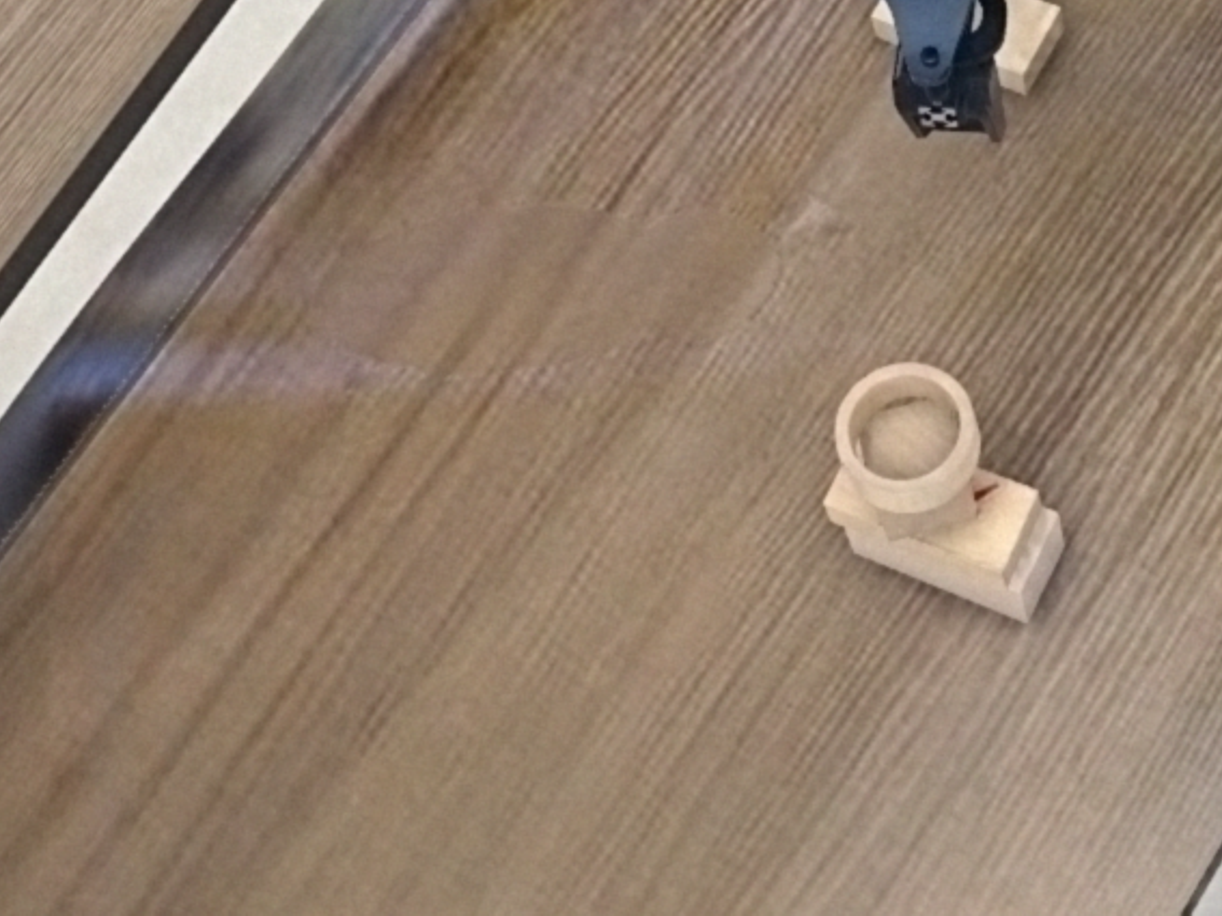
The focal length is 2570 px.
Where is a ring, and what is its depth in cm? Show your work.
Location: (914, 498)
Edges: (883, 366), (931, 508)
Size in the image = sqrt((931 - 883)**2 + (508 - 366)**2) = 150 px
True size ~ 4.4 cm
Distance = focal length * true size / size in the image = 2570 * 4.4 / 150 = 75.4 cm
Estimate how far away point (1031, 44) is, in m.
0.89
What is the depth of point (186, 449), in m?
0.90
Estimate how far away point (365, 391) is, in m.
0.90
